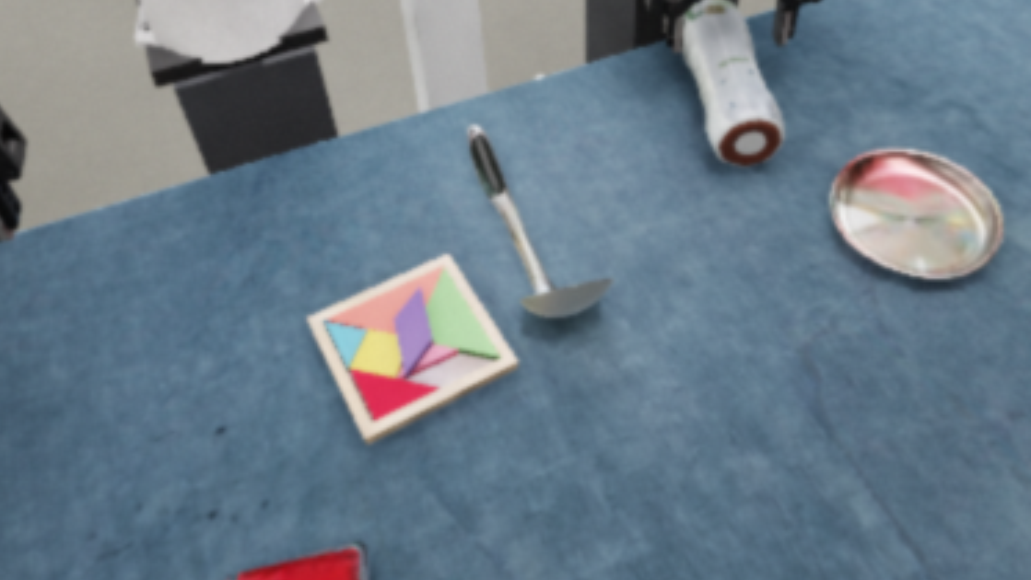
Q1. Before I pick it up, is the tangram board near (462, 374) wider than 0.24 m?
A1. no

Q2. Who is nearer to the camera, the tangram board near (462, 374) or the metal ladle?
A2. the tangram board

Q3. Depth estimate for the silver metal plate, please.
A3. 0.788 m

